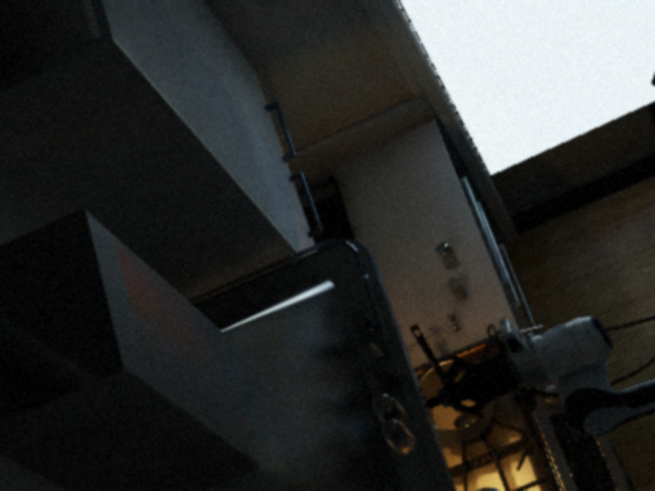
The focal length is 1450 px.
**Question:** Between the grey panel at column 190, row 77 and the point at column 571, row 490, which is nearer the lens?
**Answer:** grey panel at column 190, row 77

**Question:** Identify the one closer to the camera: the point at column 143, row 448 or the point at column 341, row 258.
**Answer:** point at column 143, row 448

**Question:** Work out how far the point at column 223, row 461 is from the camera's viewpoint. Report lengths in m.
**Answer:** 2.35

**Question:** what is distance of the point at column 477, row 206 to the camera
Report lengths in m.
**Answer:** 3.82

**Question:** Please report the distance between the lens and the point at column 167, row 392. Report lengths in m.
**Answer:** 2.11

